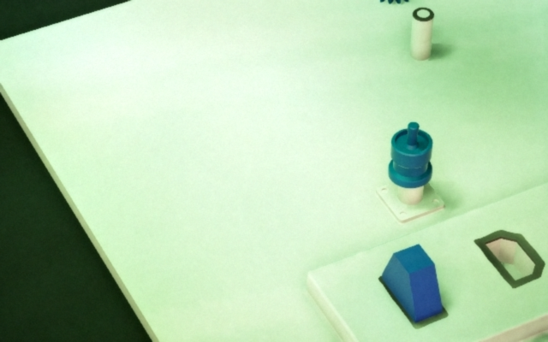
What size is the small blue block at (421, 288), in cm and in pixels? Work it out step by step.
Real size ≈ 2.4 cm
Opposite edges: (394, 253), (440, 313)
Size in pixels = √((440 - 394)² + (313 - 253)²) = 76 px
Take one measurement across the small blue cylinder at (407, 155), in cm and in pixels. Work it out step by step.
Real size ≈ 1.3 cm
Opposite edges: (390, 155), (431, 156)
Size in pixels = √((431 - 390)² + (156 - 155)²) = 41 px
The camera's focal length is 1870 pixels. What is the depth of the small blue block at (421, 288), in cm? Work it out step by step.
Depth = focal length · real size / size in pixels = 1870 · 2.4 / 76 = 59.1 cm
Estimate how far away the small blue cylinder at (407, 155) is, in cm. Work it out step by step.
Depth = focal length · real size / size in pixels = 1870 · 1.3 / 41 = 59.3 cm
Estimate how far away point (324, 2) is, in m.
0.70
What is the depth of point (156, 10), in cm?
70.1
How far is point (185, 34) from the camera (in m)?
0.69
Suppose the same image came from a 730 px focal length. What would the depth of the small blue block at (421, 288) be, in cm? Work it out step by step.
Depth = focal length · real size / size in pixels = 730 · 2.4 / 76 = 23.1 cm
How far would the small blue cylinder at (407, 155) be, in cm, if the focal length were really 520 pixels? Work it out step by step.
Depth = focal length · real size / size in pixels = 520 · 1.3 / 41 = 16.5 cm
